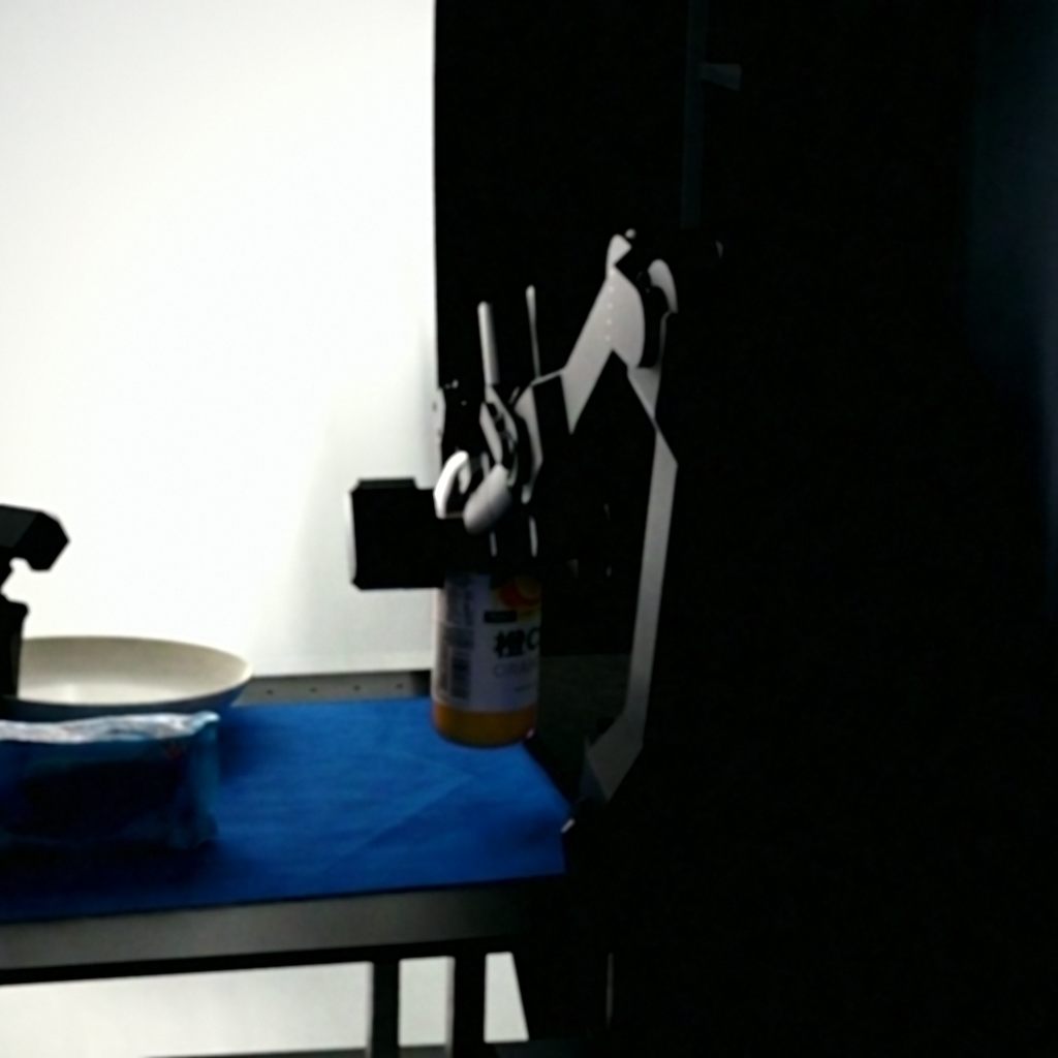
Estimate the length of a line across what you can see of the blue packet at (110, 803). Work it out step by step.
True span ≈ 7.7 cm
Opposite edges: (107, 719), (112, 852)
Span in pixels = sqrt((112 - 107)^2 + (852 - 719)^2) = 133 px
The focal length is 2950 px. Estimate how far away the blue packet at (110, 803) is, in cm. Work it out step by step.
Depth = focal length * true span / span in pixels = 2950 * 7.7 / 133 = 170.8 cm
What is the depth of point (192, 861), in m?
1.690
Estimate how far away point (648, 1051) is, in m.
1.378
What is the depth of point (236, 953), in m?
1.565
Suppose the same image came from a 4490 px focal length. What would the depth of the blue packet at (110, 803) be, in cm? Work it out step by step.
Depth = focal length * true span / span in pixels = 4490 * 7.7 / 133 = 259.9 cm
